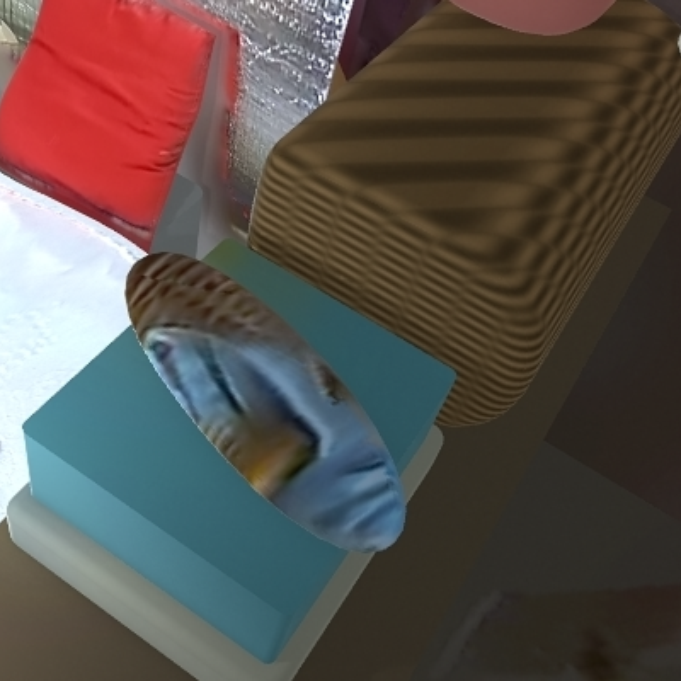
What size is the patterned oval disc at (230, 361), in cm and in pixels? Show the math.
True span: about 38.9 cm
Edges: (136, 260), (396, 539)
Apparent span = sqrt((396 - 136)^2 + (539 - 260)^2) = 381 px
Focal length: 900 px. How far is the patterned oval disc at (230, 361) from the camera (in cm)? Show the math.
Distance from the camera = focal length * true span / apparent span = 900 * 38.9 / 381 = 91.9 cm
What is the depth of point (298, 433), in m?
0.82
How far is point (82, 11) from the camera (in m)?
1.66
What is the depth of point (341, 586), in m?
0.92
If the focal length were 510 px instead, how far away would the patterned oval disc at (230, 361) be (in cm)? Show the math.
Distance from the camera = focal length * true span / apparent span = 510 * 38.9 / 381 = 52.1 cm
